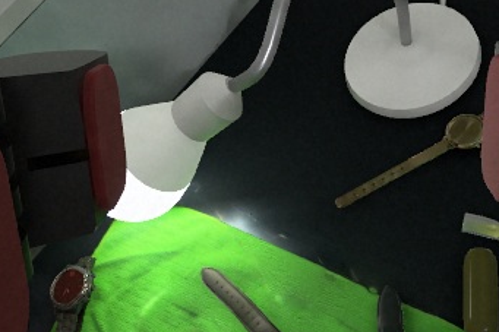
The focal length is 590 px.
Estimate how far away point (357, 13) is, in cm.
57.9
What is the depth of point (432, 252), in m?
0.446
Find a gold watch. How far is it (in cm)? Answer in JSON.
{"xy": [464, 138], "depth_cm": 47.3}
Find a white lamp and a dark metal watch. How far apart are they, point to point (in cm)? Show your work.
White lamp: pixel (392, 62), depth ≈ 50.9 cm
Dark metal watch: pixel (81, 281), depth ≈ 51.5 cm
Difference across the image ≈ 33.1 cm
Depth difference = 51.5 - 50.9 = 0.6 cm
Distance = √(difference across the image² + depth difference²) = √(33.1² + 0.6²) = 33.1 cm
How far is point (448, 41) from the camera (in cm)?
50.5
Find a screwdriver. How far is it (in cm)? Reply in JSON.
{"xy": [476, 323], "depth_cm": 38.9}
